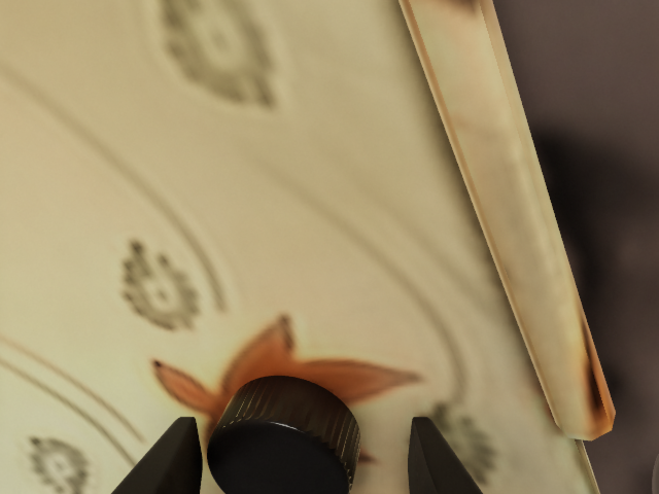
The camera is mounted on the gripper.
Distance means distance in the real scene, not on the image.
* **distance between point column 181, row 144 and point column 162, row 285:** 3.0 cm
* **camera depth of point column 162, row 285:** 10.8 cm
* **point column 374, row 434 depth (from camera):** 11.9 cm
